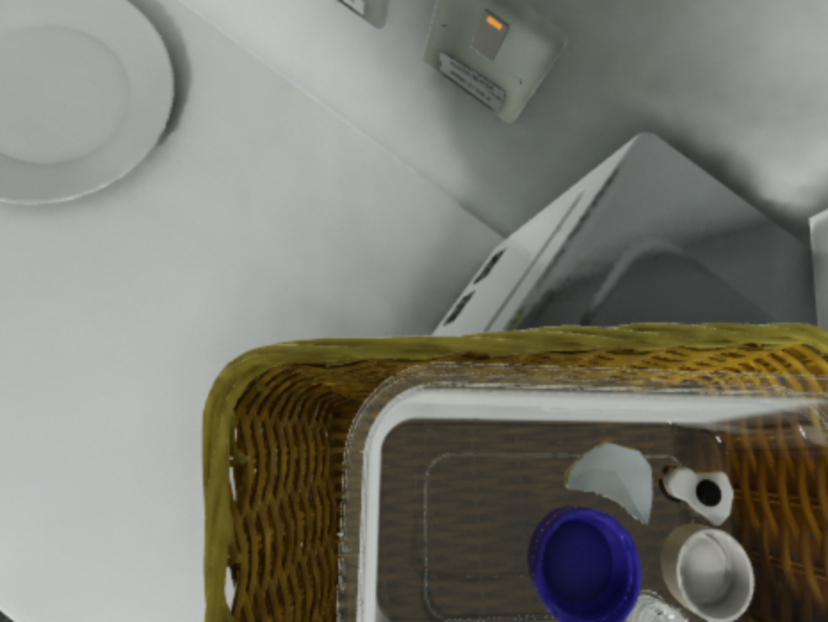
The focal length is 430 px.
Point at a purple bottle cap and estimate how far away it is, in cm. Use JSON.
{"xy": [581, 589], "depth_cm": 15.6}
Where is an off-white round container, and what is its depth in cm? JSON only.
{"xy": [695, 581], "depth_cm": 16.3}
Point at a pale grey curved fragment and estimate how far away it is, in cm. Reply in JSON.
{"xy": [634, 496], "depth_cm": 16.2}
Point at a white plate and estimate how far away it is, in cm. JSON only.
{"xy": [9, 75], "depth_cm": 46.5}
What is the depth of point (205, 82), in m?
0.494
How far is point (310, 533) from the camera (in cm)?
16.6
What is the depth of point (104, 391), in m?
0.424
